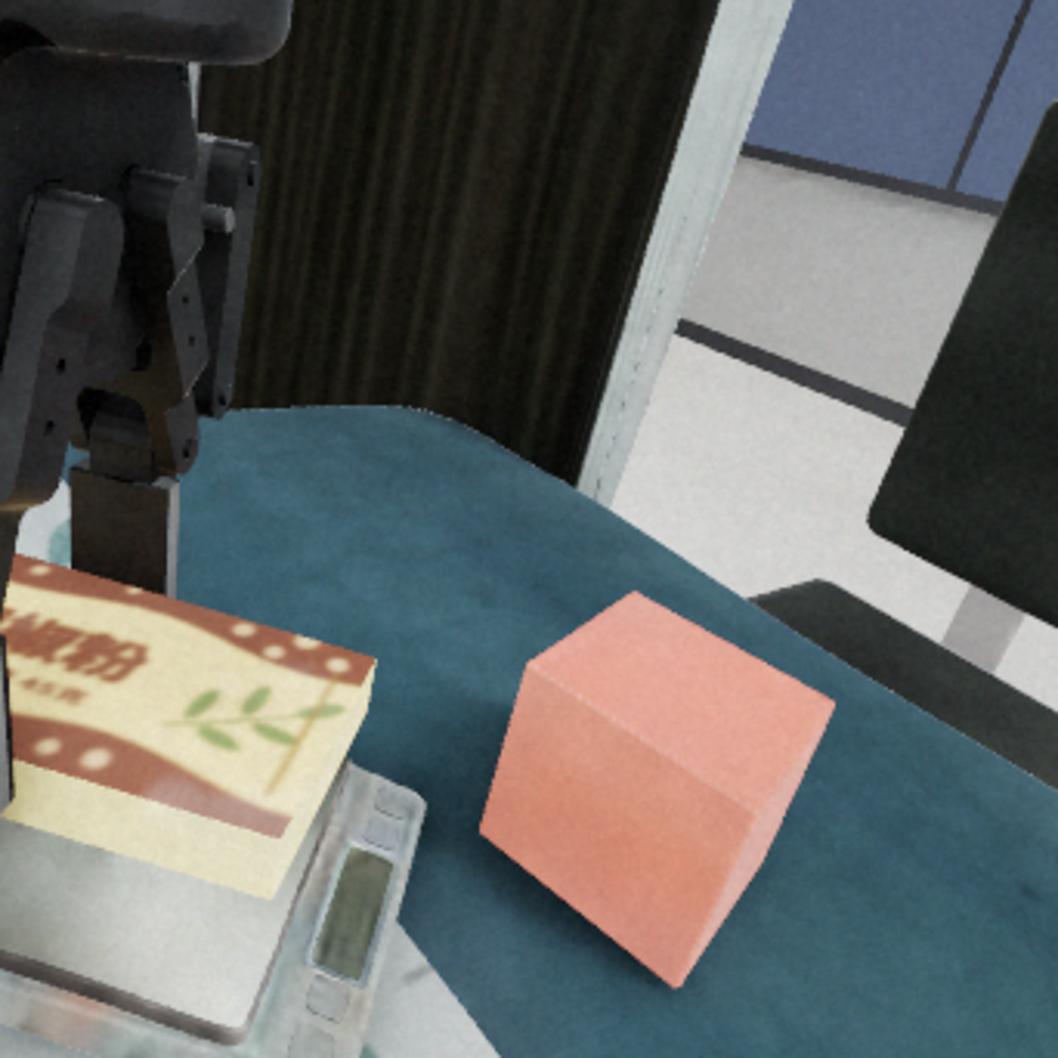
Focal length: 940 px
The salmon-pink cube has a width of 3.4 inches.
